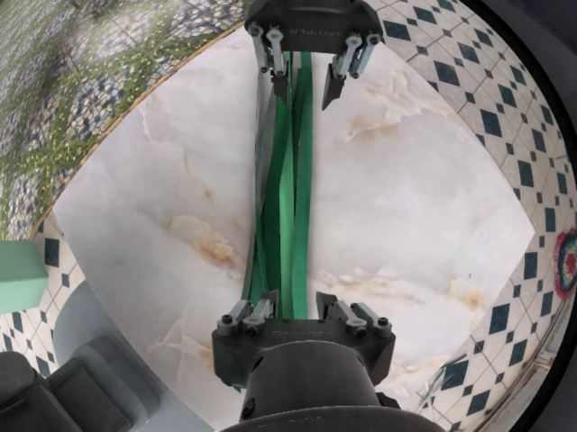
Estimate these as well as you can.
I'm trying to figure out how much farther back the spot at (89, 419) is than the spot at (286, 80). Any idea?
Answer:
10.1 centimetres
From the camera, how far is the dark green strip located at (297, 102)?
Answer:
30.1 centimetres
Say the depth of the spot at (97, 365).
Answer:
37.5 centimetres
